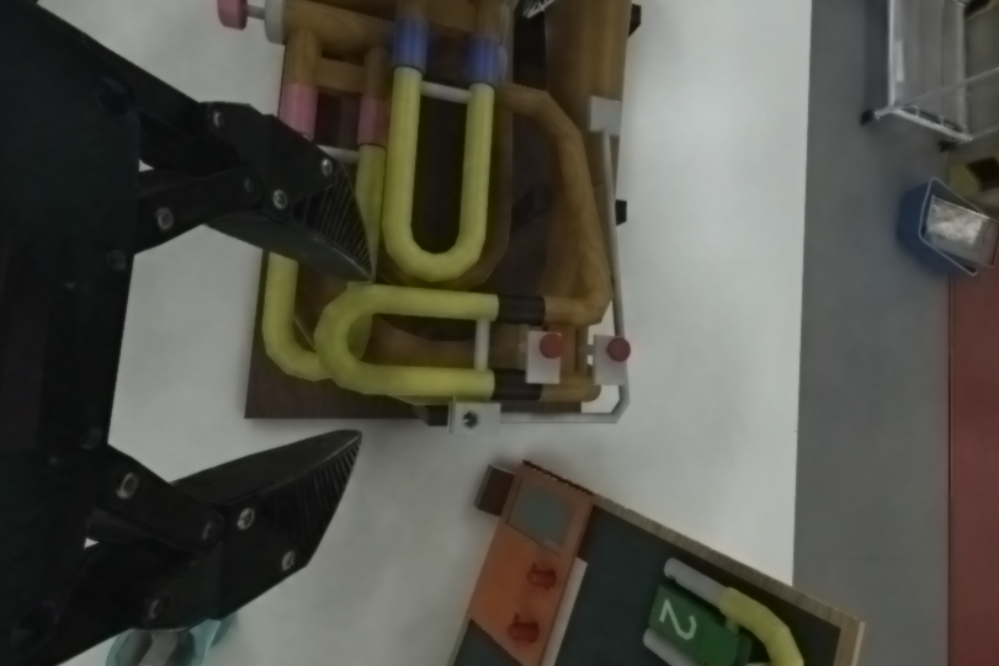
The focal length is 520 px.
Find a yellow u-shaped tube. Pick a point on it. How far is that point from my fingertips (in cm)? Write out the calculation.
Where the fingertips would meet: at (361, 355), depth: about 20.3 cm
Yellow u-shaped tube: at (429, 303), depth: about 22.0 cm
Ahead = object depth - fingertip depth = 22.0 - 20.3 = 1.7 cm
Right of the fingertips: about 2.3 cm
Down from the fingertips: about -2.0 cm
Total distance = sqrt(ahead^2 + right^2 + down^2) = sqrt(1.7^2 + 2.3^2 + (-2.0)^2) = 3.5 cm
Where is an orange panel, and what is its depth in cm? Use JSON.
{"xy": [536, 528], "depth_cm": 33.7}
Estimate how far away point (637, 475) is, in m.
0.415
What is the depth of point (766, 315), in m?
0.475
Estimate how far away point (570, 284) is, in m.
0.297
